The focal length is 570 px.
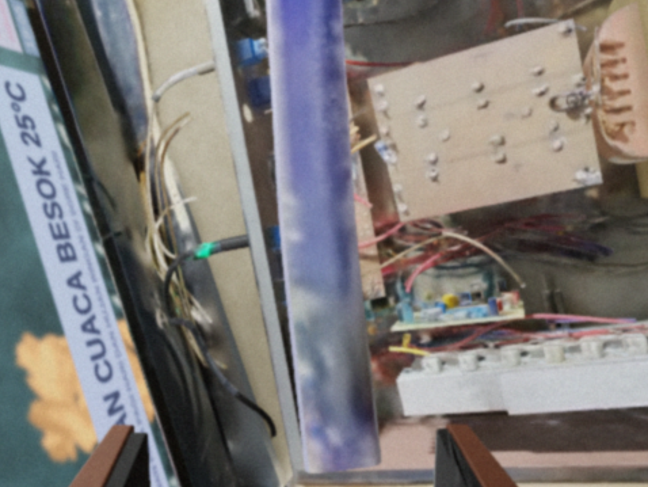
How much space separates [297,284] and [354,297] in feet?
0.04

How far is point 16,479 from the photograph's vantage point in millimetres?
299

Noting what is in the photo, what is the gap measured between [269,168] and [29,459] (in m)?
0.25

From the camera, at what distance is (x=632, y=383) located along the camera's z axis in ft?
1.10

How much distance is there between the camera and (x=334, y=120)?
10.9cm

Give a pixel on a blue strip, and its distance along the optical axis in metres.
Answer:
(298, 42), 0.109 metres

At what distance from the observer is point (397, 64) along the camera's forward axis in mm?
431

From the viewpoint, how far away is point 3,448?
0.30 m

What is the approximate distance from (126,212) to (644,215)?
40.6 centimetres

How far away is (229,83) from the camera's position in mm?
372

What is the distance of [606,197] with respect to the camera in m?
0.42

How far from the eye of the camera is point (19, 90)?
0.40 m

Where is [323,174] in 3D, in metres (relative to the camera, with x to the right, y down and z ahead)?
(-0.001, -0.013, 0.109)

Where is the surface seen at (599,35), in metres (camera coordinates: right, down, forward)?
(0.154, -0.118, 0.341)
